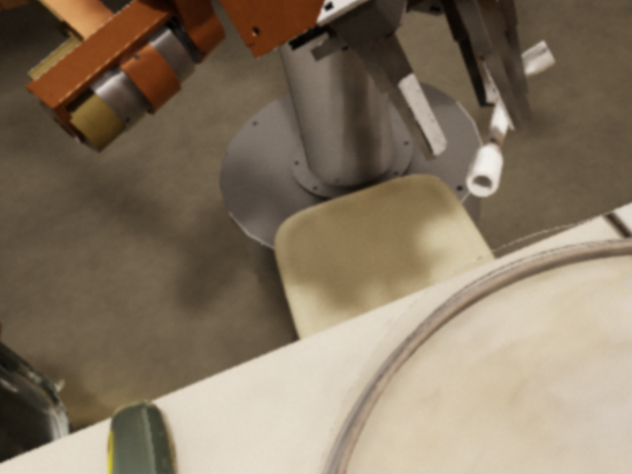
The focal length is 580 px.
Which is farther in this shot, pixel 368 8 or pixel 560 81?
pixel 560 81

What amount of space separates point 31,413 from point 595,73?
1724mm

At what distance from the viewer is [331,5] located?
0.213 m

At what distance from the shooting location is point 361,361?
14.16 inches

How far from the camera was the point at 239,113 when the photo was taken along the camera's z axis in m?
1.936

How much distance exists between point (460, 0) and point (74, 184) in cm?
181.6

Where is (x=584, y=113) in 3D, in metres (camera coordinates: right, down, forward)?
(0.798, -0.367, 1.613)

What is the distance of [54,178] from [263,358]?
1.728m

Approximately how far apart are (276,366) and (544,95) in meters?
1.600

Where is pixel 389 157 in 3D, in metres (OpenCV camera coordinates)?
(0.147, -0.156, 1.109)

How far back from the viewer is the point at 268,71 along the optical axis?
2061 millimetres

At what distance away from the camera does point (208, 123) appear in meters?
1.934

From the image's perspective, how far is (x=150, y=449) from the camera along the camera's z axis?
324 mm

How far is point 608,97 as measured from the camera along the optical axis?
163.5 cm

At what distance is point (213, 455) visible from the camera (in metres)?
0.344

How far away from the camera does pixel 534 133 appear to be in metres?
1.604

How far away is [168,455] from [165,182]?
1.527 m

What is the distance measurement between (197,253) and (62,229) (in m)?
0.441

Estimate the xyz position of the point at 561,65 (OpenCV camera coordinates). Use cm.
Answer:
(80.0, -55.9, 177.2)
